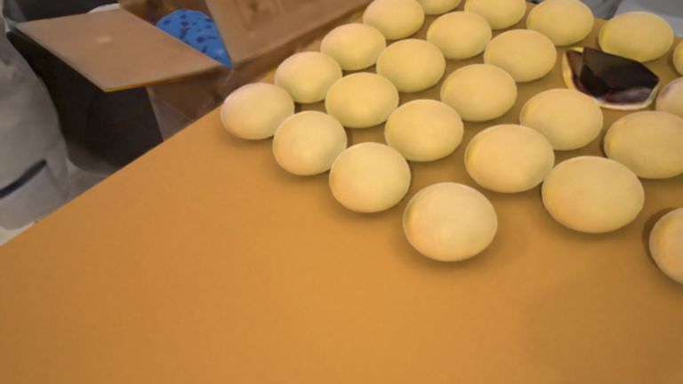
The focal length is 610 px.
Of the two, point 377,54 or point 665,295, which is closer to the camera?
point 665,295

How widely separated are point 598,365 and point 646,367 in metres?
0.021

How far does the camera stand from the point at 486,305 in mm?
306

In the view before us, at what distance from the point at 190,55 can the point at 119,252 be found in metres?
0.268

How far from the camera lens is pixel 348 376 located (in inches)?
11.10

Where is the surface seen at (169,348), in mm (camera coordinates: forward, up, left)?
(302, -78, 85)

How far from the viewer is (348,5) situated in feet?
1.999

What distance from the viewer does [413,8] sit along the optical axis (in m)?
0.510

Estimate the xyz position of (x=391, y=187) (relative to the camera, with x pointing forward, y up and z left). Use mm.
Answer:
(348, 3, -29)

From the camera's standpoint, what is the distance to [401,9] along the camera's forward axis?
50.7cm

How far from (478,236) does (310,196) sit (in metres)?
0.112

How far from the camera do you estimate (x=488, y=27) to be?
48.3 cm

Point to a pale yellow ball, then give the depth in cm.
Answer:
(436, 234), 31.5 cm

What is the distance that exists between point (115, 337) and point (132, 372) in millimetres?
26

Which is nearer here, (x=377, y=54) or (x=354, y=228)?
(x=354, y=228)

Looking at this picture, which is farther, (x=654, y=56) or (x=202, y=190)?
(x=654, y=56)

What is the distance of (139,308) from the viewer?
323 mm

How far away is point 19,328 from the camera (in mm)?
319
